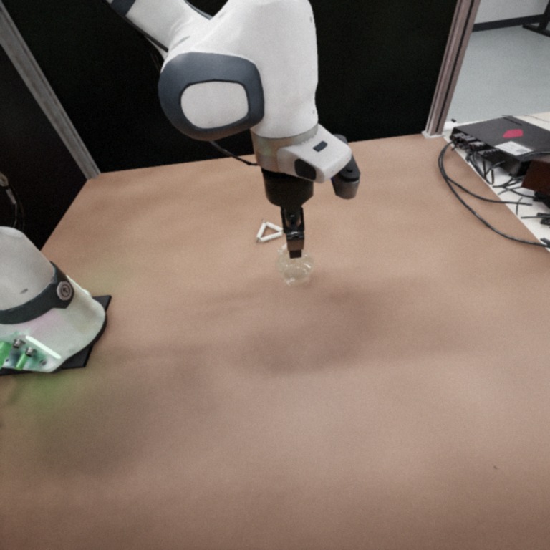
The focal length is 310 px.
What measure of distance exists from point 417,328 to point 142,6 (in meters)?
0.612

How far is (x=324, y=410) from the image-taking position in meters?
0.484

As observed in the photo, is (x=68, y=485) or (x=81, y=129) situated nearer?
(x=68, y=485)

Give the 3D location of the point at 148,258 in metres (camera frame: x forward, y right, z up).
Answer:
(0.766, -0.314, 0.042)

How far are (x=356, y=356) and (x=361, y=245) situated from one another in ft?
0.924

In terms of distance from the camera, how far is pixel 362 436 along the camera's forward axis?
0.454m

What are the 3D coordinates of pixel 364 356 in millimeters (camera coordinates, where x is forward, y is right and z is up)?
(535, 155, -142)

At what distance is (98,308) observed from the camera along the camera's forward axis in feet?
2.079

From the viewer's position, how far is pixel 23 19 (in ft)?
2.598

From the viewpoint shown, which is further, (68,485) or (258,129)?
(68,485)

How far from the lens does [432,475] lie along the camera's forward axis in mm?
415

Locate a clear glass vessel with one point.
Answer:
(301, 268)

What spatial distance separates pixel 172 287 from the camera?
69.1cm

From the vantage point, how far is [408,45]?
0.905 m

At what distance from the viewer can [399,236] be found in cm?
72.2

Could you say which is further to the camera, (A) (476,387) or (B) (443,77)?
(B) (443,77)

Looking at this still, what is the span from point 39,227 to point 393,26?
1.123 metres

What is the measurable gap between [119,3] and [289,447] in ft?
1.970
